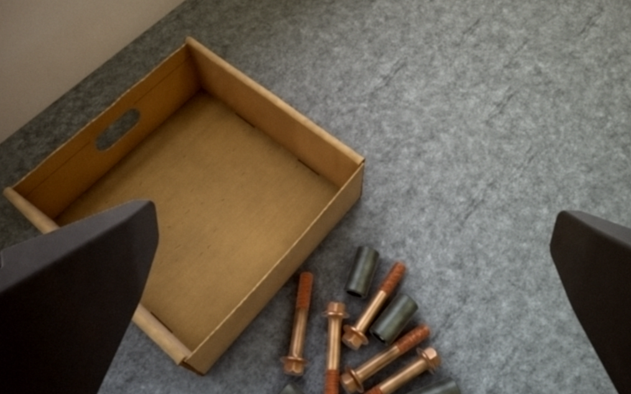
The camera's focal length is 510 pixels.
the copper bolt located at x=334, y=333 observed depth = 0.36 m
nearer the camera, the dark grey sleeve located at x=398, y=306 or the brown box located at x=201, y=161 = the dark grey sleeve
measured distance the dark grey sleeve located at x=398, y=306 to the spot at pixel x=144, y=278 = 0.28 m
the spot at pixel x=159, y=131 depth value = 0.44 m
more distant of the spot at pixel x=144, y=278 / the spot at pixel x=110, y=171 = the spot at pixel x=110, y=171
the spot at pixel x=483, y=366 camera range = 0.36 m
